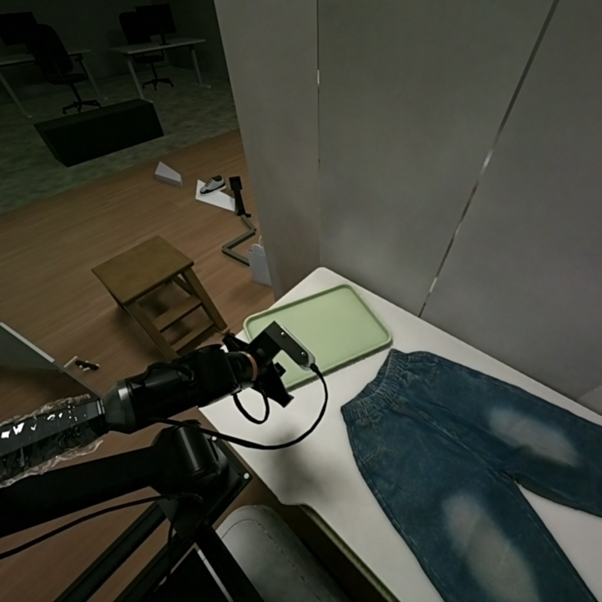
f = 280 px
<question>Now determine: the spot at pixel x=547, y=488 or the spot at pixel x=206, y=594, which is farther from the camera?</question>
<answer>the spot at pixel x=547, y=488</answer>
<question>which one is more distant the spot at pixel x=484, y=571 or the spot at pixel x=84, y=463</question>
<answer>the spot at pixel x=484, y=571</answer>
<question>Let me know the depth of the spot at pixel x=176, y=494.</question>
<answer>38.6 cm</answer>
